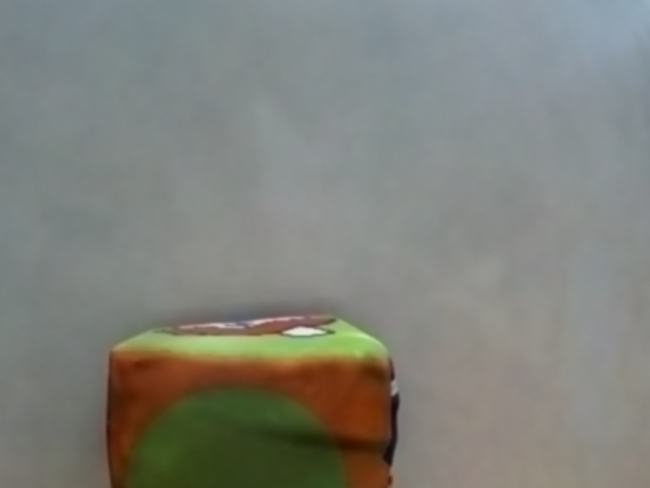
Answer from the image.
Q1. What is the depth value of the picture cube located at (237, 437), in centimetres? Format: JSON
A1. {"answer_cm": 9.5}

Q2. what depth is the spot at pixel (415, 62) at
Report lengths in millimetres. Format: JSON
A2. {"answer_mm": 203}

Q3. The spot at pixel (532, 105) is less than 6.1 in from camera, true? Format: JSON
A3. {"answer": false}

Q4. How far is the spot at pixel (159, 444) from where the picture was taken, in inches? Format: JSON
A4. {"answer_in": 3.6}

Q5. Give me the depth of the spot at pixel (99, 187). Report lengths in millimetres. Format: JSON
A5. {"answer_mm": 164}

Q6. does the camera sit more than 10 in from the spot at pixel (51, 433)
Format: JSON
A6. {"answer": false}

